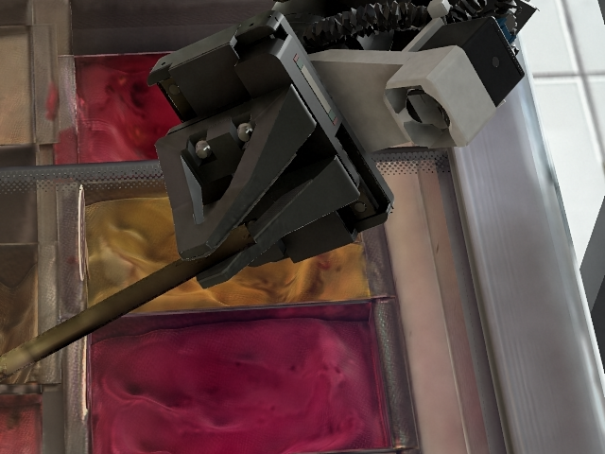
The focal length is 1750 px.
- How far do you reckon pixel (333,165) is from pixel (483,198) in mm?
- 420 mm
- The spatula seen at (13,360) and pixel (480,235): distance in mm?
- 467 mm
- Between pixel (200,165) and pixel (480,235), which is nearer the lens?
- Pixel (200,165)
